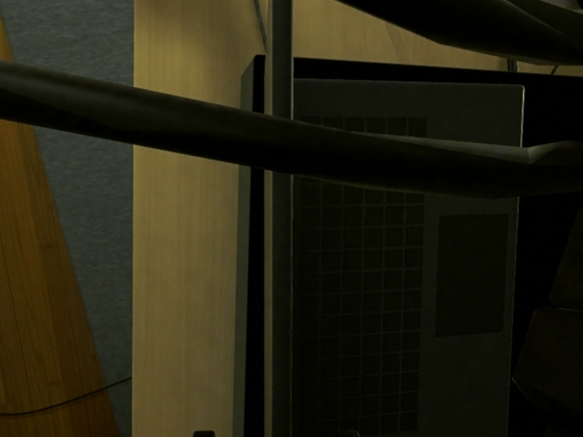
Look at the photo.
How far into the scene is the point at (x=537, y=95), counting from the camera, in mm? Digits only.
406
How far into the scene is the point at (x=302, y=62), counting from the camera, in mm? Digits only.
347
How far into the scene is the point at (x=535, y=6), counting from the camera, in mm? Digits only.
34
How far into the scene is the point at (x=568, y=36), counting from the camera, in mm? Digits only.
36
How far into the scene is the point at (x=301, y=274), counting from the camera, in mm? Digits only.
359
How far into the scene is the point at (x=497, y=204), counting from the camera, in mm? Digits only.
395
